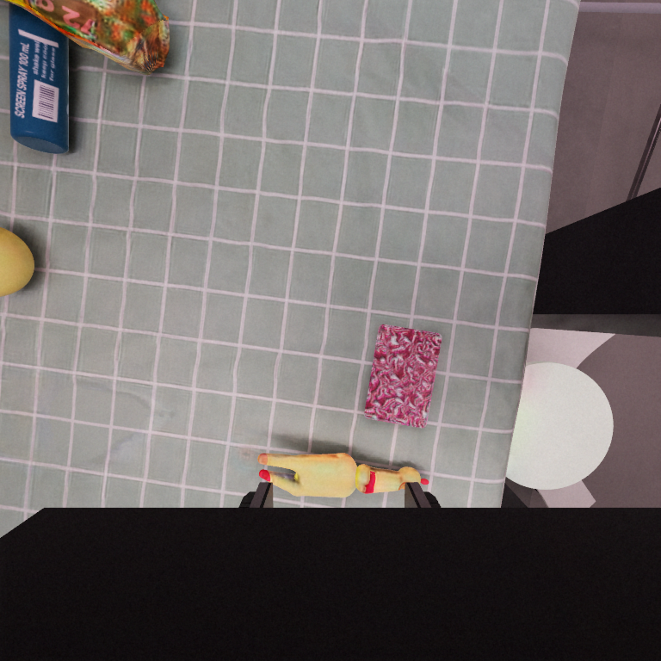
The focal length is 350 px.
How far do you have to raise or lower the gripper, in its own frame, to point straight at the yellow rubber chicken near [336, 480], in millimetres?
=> 40 millimetres down
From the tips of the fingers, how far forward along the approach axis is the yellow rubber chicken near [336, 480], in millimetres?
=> 97 millimetres
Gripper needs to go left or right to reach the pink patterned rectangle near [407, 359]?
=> right
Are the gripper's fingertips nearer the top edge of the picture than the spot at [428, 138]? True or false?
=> false
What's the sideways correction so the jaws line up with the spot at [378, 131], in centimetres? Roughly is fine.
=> 4 centimetres right
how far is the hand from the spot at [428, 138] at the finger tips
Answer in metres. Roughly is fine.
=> 0.29 metres
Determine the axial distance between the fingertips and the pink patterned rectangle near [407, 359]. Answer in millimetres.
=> 119 millimetres
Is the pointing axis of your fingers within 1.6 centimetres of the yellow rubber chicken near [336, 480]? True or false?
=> false
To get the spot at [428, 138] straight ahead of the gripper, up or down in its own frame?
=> up
